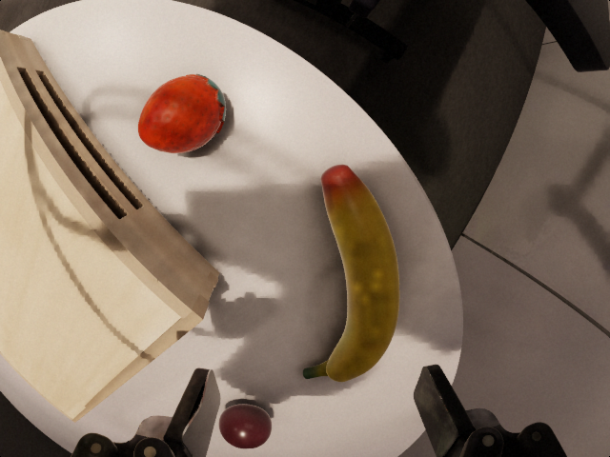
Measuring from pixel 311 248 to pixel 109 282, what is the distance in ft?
0.424

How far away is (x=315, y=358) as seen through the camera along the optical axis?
0.211 meters

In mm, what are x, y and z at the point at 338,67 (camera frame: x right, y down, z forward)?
(117, -560, 787)

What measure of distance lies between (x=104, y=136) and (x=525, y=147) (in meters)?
1.308

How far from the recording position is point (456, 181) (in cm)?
95.9

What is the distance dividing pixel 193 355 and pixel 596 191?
3.537ft

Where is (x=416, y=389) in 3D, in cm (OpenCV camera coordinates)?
(4.8, 7.1, 9.2)

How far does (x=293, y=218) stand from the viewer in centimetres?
16.9

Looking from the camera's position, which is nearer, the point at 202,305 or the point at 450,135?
the point at 202,305

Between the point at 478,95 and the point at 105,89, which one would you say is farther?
the point at 478,95

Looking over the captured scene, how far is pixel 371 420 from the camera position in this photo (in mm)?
261

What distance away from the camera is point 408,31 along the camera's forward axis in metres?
0.750

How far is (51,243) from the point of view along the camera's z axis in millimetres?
103

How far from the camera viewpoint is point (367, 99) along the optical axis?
0.832 m

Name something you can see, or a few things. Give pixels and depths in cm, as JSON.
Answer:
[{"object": "yellow toy banana", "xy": [361, 244], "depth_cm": 14.3}, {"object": "toy plum", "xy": [234, 422], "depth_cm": 19.2}, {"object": "red toy fruit", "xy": [162, 122], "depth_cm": 10.4}]

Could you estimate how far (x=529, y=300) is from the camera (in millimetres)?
596

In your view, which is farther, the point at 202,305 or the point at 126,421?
the point at 126,421

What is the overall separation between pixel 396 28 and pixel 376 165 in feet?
3.178
